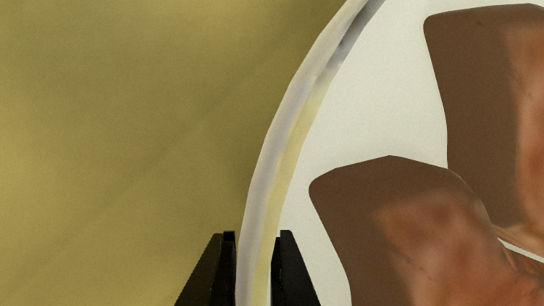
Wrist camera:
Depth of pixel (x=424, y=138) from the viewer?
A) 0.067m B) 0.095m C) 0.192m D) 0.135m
D
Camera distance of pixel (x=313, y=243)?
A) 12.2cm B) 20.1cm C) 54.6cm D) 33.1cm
A
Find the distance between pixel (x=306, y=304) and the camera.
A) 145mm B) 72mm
B
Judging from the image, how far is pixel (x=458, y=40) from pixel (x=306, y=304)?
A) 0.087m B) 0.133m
A
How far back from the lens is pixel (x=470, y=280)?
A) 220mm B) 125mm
B
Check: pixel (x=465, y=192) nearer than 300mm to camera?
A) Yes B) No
A
